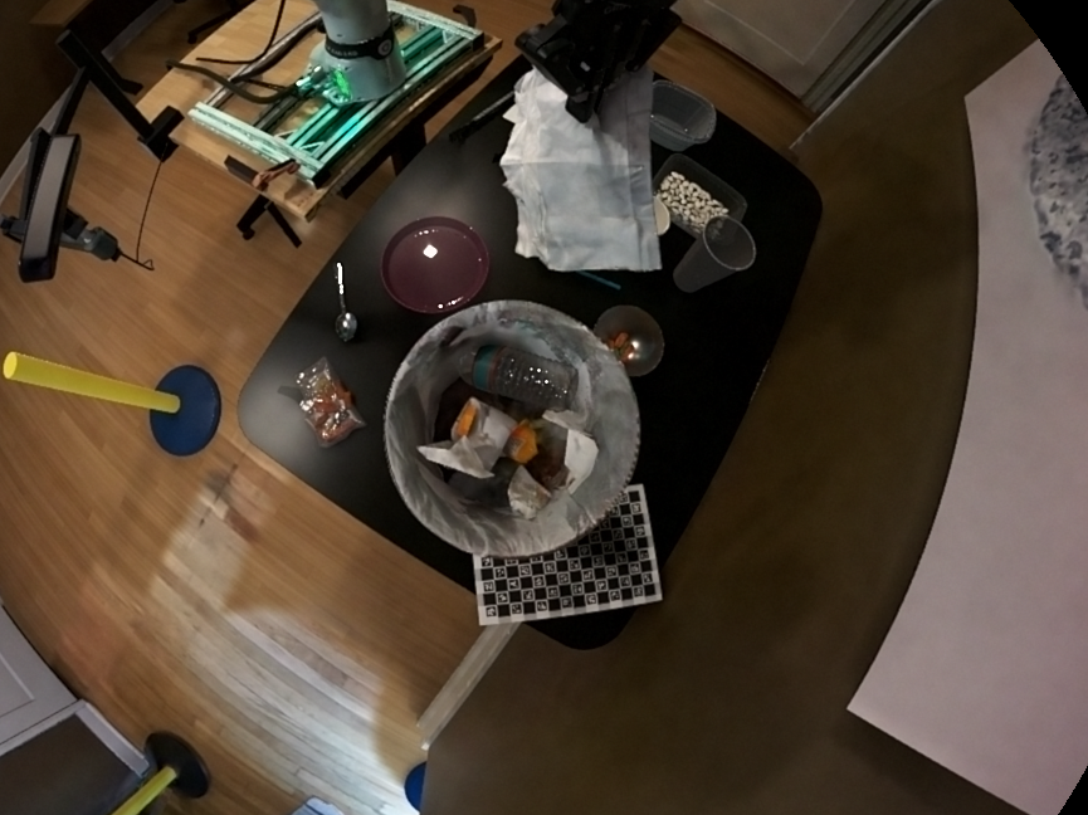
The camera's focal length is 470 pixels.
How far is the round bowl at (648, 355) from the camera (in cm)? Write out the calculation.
Real span ≈ 12.1 cm
Opposite edges: (610, 308), (655, 365)
Span in pixels = sqrt((655 - 610)^2 + (365 - 308)^2) = 73 px
Depth = focal length * real span / span in pixels = 470 * 12.1 / 73 = 77.9 cm
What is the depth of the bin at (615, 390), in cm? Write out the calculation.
Real span ≈ 27.9 cm
Opposite edges: (454, 545), (569, 315)
Span in pixels = sqrt((569 - 454)^2 + (545 - 315)^2) = 257 px
Depth = focal length * real span / span in pixels = 470 * 27.9 / 257 = 51.0 cm
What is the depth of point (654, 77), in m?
0.838
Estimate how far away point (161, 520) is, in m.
1.424
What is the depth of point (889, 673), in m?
0.224
